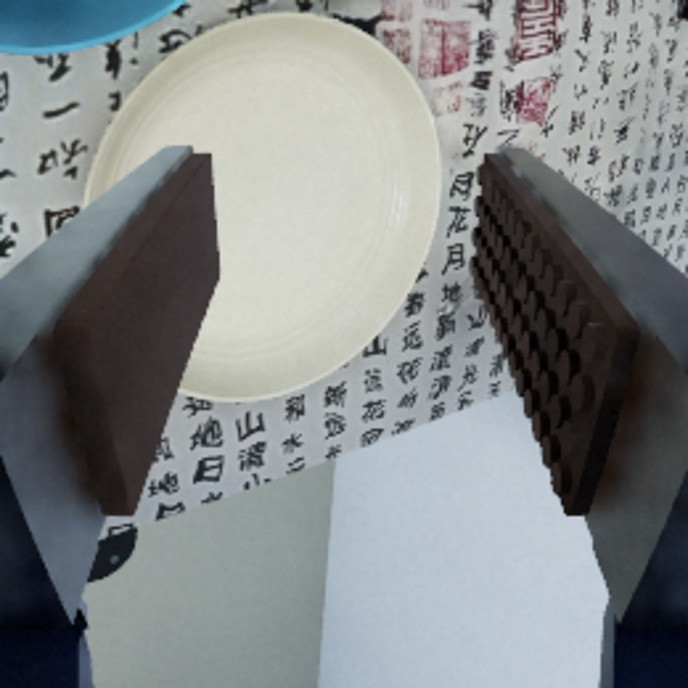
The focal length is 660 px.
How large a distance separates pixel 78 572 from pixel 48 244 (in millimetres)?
31

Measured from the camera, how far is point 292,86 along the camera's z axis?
0.995 feet

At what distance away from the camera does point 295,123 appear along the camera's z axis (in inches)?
12.34

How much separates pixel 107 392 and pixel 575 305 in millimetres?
39

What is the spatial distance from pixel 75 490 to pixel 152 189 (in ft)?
0.125

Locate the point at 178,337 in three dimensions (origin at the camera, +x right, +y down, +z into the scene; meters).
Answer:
(-0.019, -0.001, 0.075)

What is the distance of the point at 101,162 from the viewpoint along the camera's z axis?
0.249 m

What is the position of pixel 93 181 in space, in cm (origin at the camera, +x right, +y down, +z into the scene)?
(-10.0, -6.5, 24.7)

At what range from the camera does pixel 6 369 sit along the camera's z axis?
0.130ft

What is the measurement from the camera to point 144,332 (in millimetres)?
61

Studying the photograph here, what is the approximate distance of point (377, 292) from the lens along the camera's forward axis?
377 millimetres

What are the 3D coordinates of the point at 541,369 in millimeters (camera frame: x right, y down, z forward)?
(20, 2, 64)

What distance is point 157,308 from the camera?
66 millimetres

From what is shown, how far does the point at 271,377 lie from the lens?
354 mm

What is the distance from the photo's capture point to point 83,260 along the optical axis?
0.181ft
